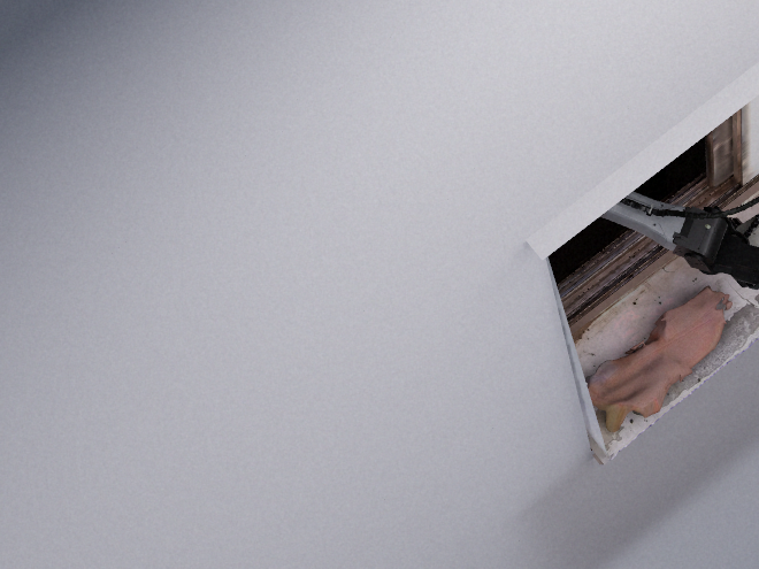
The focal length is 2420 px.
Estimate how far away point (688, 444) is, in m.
4.45
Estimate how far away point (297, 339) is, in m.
2.56
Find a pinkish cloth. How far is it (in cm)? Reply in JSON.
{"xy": [689, 333], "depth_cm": 393.2}
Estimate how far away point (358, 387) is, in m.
2.84
